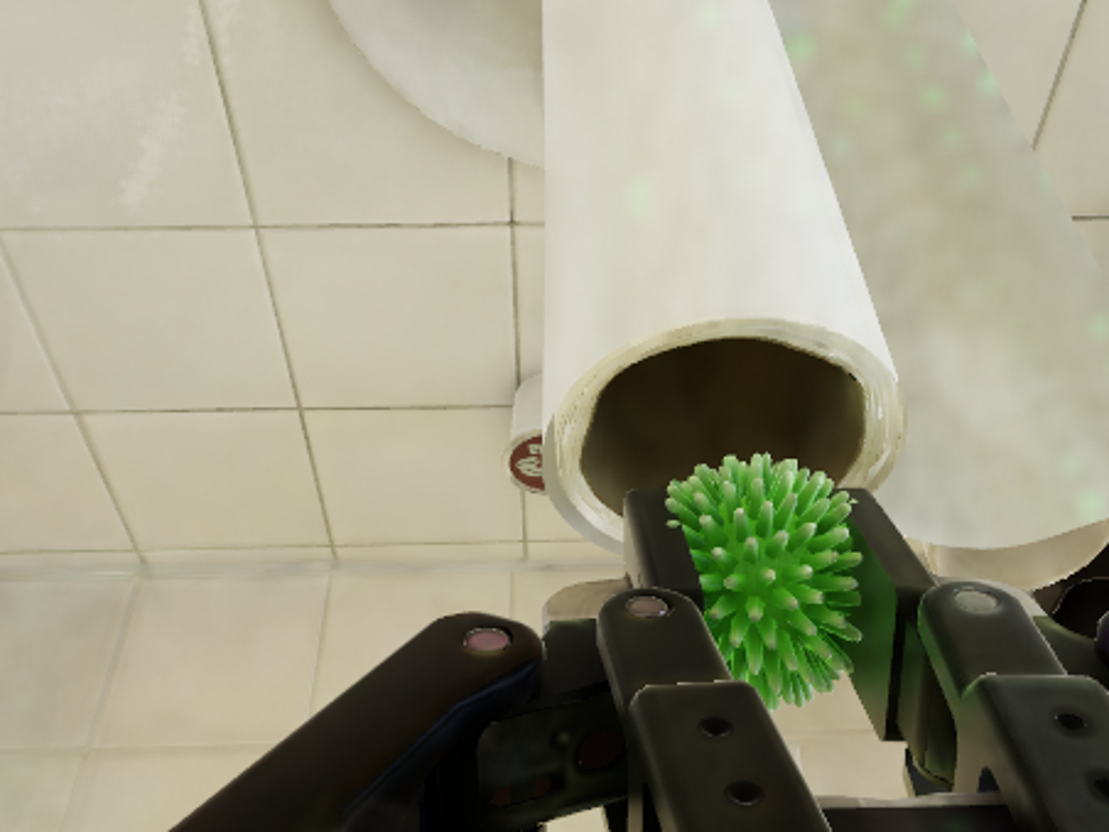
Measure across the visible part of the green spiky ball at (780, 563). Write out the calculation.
True span: about 3.6 cm
Edges: (742, 461), (829, 691)
Span in the image = sqrt((829 - 742)^2 + (691 - 461)^2) = 246 px
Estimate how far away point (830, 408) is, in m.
0.20
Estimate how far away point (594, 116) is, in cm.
21.9
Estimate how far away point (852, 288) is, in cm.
18.1
